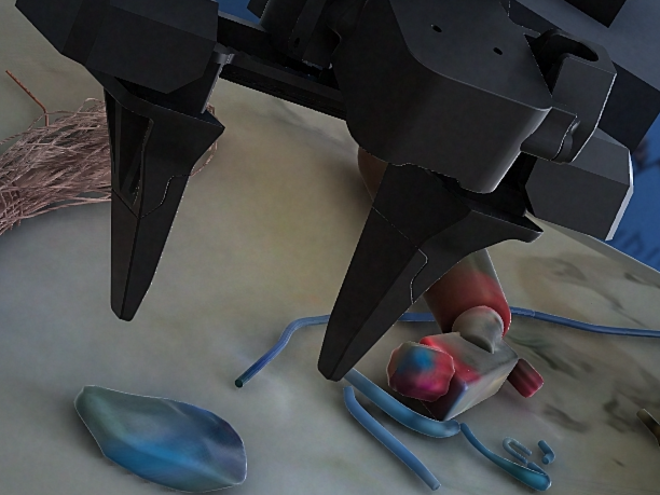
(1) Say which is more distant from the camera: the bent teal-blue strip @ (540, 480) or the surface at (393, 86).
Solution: the bent teal-blue strip @ (540, 480)
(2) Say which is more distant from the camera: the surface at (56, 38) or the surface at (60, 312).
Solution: the surface at (60, 312)
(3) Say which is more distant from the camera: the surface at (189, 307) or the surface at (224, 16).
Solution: the surface at (189, 307)
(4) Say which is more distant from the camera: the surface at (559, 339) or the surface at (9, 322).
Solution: the surface at (559, 339)
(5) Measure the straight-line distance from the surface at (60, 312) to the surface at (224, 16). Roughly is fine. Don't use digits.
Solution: fourteen centimetres
